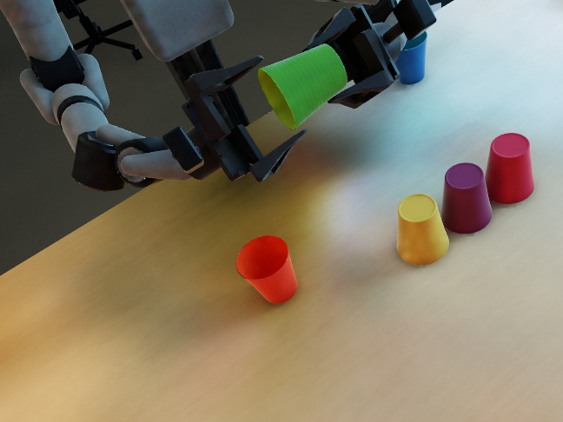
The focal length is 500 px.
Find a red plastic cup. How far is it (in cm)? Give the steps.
Pixel: (280, 279)
Opposite edges: (247, 243), (296, 291)
Size in the image = √((296 - 247)² + (291 - 243)²) = 69 px
Actual size ≈ 10.0 cm
Depth = focal length × actual size / size in the image = 500 × 10.0 / 69 = 72.5 cm
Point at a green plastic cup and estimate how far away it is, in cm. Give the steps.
Pixel: (321, 73)
Opposite edges: (292, 56), (318, 108)
Size in the image = √((318 - 292)² + (108 - 56)²) = 58 px
Actual size ≈ 6.2 cm
Depth = focal length × actual size / size in the image = 500 × 6.2 / 58 = 53.4 cm
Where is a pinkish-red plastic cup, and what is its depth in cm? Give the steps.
Pixel: (506, 173)
Opposite edges: (504, 133), (512, 203)
Size in the image = √((512 - 504)² + (203 - 133)²) = 70 px
Actual size ≈ 10.3 cm
Depth = focal length × actual size / size in the image = 500 × 10.3 / 70 = 73.6 cm
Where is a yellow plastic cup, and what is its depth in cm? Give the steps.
Pixel: (416, 229)
Opposite edges: (423, 193), (423, 264)
Size in the image = 264 - 193 = 71 px
Actual size ≈ 10.2 cm
Depth = focal length × actual size / size in the image = 500 × 10.2 / 71 = 71.8 cm
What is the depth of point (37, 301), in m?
0.86
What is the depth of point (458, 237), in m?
0.73
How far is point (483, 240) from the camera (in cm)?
72.2
